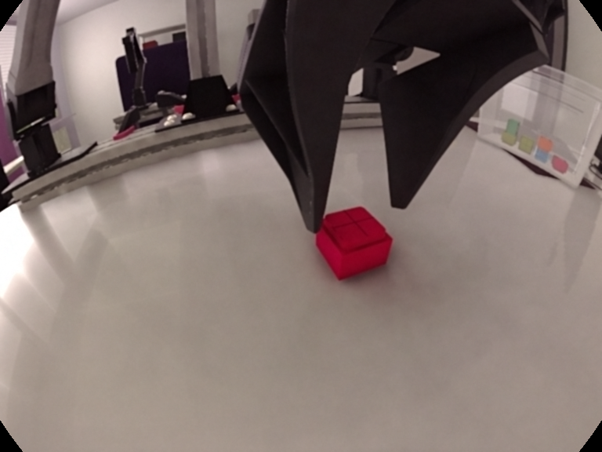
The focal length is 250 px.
Note to self: check how much farther pixel 48,200 is from the camera than pixel 476,286.
Answer:
Relative to the camera, pixel 48,200 is deeper than pixel 476,286 by 0.113 m.
Note to self: check how much farther pixel 445,195 is from the camera than the red toy brick at pixel 357,241.
Answer:
Relative to the camera, pixel 445,195 is deeper than the red toy brick at pixel 357,241 by 0.083 m.
Note to self: check how much farther pixel 194,82 is from the camera than pixel 255,179.
Answer:
Relative to the camera, pixel 194,82 is deeper than pixel 255,179 by 0.035 m.
